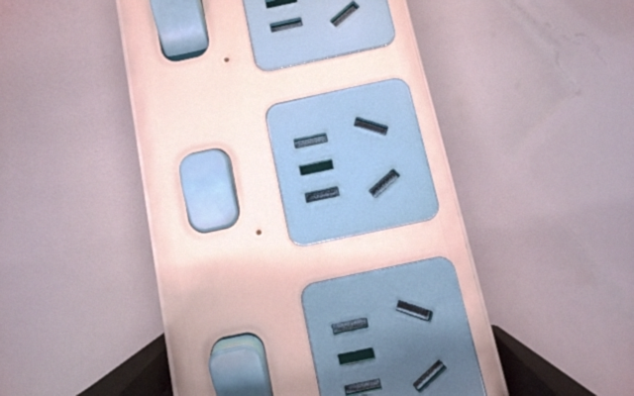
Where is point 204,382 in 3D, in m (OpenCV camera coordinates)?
(-0.024, 0.039, 0.087)

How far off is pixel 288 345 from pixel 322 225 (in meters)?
0.027

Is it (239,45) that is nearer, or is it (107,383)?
(107,383)

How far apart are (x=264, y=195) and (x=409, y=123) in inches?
1.44

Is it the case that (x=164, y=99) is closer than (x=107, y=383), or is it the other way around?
(x=107, y=383)

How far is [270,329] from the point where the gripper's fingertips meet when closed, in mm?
25

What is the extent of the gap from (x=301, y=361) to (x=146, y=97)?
0.070 metres

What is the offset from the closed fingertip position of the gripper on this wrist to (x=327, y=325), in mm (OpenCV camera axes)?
(-3, -10, -19)

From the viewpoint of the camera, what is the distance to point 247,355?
3.27 inches

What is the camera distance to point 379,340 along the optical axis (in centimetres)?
8.6

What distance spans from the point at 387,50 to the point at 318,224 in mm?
44

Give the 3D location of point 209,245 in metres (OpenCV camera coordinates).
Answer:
(-0.024, 0.010, 0.091)

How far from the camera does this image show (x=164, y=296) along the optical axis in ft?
0.296

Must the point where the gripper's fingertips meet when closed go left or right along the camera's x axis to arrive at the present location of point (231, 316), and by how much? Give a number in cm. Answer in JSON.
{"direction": "left", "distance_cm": 2.3}

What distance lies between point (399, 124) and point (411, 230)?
2.4cm

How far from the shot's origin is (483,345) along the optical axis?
86mm

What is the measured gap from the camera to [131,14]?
0.325 feet

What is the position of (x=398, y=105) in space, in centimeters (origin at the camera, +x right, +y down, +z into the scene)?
(1.9, -2.1, 9.3)

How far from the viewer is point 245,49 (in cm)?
9.7

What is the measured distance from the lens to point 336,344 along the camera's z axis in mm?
86

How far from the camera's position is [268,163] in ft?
0.304

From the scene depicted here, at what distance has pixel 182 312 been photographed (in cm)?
8.9

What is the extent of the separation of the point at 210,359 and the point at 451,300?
2.03 inches
